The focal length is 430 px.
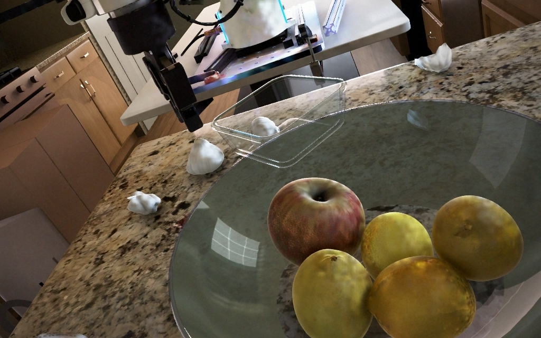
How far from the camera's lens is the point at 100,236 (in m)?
0.607

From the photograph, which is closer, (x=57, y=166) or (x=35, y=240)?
(x=35, y=240)

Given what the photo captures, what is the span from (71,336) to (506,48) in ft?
2.208

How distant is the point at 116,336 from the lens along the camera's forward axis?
43.0 centimetres

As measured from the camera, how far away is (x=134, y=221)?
60.8 centimetres

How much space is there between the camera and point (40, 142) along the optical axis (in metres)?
1.659

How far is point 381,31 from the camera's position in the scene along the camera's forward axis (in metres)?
0.880

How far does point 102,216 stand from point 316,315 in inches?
18.13

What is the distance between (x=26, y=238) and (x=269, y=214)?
1.509 meters

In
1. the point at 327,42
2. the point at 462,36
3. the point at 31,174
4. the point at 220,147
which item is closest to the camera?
the point at 220,147

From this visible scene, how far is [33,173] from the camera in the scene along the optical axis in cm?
155.8

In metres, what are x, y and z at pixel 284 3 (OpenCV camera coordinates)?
(0.047, -0.558, 1.449)

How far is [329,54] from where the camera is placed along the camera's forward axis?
909mm

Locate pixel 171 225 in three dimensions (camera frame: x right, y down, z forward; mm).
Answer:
(-130, 74, 564)

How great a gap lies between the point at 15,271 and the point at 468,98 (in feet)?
5.455

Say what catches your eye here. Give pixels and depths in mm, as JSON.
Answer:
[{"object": "yellow lemon", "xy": [407, 307], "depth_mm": 273}, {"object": "white garlic peel", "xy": [445, 52], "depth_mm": 651}, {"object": "white garlic bulb", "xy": [207, 157], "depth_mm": 621}]

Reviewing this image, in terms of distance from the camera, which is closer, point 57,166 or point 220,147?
point 220,147

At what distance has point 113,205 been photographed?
671 mm
